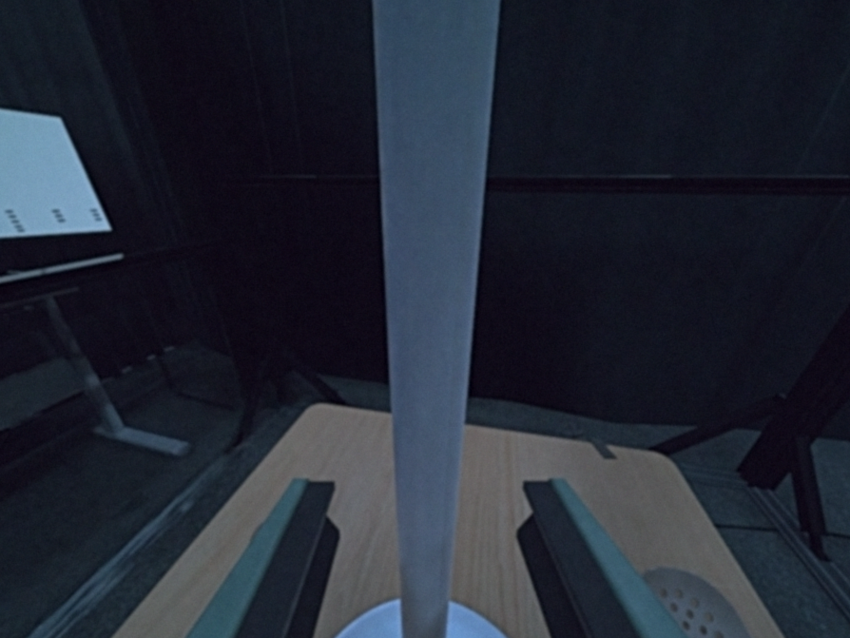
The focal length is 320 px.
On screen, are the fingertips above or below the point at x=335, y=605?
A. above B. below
A
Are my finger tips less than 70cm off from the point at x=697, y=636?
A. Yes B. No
A
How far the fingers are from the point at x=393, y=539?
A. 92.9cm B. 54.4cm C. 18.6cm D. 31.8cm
D
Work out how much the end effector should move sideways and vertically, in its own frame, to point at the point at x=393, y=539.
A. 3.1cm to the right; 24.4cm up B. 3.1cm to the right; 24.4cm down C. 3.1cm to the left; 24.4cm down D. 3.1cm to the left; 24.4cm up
C
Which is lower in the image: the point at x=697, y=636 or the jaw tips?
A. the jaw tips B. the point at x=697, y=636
B
